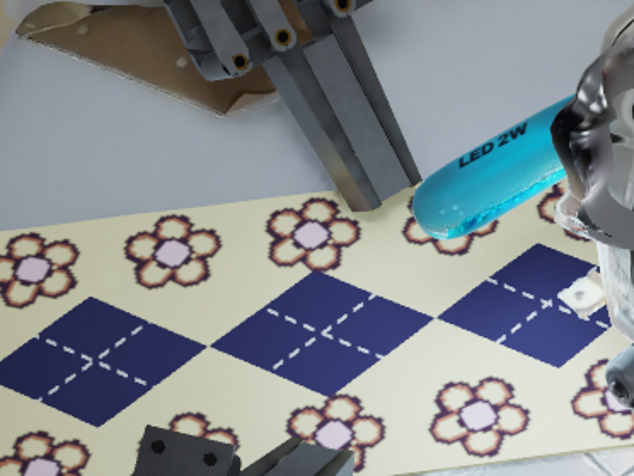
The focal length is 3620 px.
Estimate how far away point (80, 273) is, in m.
1.29
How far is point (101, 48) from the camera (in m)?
1.37
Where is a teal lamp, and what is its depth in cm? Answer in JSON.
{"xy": [452, 186], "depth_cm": 113.4}
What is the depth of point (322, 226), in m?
1.30
